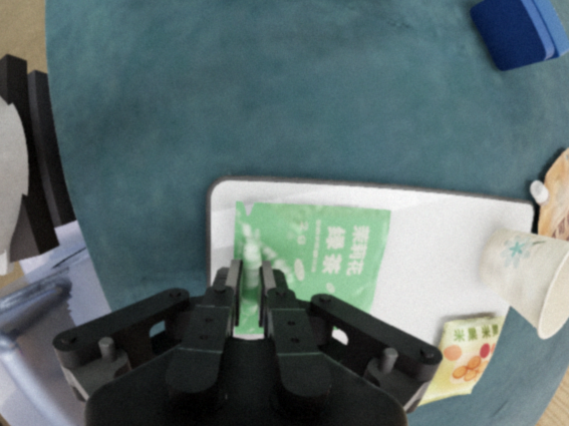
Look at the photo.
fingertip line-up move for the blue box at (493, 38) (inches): right: 8; up: 7
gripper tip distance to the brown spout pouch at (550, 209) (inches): 12
